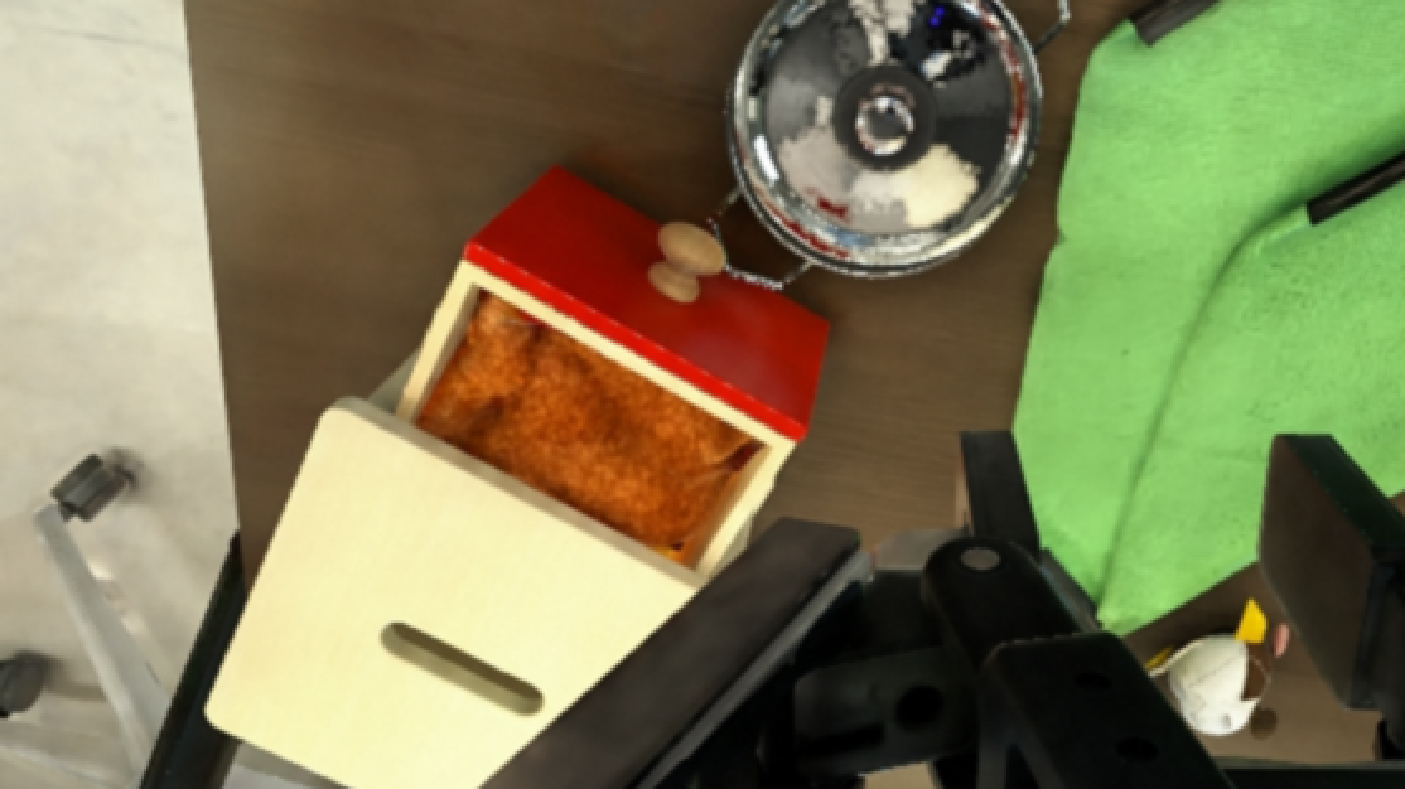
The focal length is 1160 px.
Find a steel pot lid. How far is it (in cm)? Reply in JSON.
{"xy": [879, 149], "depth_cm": 36.5}
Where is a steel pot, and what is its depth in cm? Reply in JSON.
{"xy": [841, 263], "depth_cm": 39.9}
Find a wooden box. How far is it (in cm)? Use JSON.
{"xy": [417, 654], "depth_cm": 40.2}
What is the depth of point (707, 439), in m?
0.387
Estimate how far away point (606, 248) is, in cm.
37.8
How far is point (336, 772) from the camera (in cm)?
42.5
